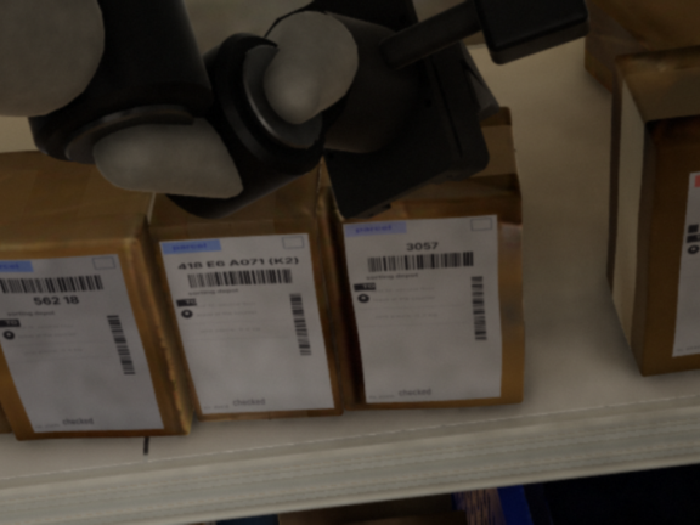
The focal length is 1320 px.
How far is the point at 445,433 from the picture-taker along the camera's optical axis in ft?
2.399

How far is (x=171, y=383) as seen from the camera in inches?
28.29

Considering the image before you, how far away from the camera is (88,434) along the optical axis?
2.459 feet

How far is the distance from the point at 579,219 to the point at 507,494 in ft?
0.642

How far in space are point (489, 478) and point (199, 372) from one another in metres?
0.176

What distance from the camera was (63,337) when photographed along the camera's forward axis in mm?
699

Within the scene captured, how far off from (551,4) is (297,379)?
0.287 meters

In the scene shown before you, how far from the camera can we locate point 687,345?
73.3 centimetres

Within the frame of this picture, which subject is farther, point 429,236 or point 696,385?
point 696,385

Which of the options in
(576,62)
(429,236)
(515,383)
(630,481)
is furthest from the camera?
(630,481)

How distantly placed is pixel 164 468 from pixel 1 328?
119 millimetres

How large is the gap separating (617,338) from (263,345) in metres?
0.213

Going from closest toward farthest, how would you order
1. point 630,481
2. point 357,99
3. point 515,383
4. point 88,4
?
point 88,4 → point 357,99 → point 515,383 → point 630,481

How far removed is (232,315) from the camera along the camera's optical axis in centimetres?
69.8

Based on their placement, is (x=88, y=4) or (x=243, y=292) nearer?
(x=88, y=4)

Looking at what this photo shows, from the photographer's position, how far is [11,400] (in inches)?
28.80

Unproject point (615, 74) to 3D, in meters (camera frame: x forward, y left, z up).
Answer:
(0.715, -0.144, 0.102)

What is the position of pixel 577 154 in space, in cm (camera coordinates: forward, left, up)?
(91.5, -15.8, 7.4)

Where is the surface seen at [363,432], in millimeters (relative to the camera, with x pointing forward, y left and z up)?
(737, -8, -95)

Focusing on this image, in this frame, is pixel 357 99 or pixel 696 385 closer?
pixel 357 99

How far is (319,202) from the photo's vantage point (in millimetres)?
662

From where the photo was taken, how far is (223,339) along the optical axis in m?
0.709

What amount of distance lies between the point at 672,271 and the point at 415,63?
0.211 m
